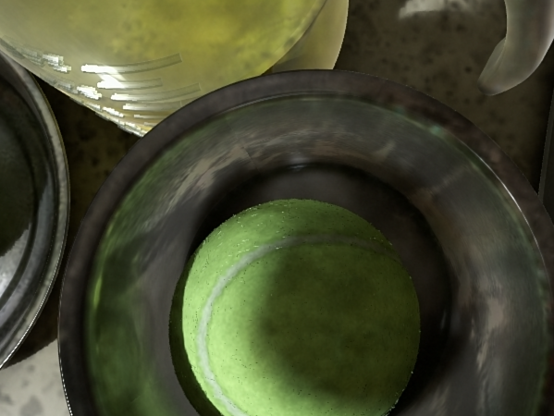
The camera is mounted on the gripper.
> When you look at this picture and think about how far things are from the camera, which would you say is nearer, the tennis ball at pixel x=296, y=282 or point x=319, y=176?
The tennis ball at pixel x=296, y=282.
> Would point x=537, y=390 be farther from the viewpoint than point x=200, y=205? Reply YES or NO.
NO.
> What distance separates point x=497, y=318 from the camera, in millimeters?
Roughly 163 mm.
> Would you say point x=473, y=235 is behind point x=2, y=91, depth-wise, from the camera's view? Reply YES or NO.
NO.
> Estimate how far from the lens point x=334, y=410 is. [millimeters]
Roughly 151 mm.
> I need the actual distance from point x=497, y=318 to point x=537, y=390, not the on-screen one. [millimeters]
Roughly 31 mm.
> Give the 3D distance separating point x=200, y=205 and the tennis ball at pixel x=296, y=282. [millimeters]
Roughly 58 mm.
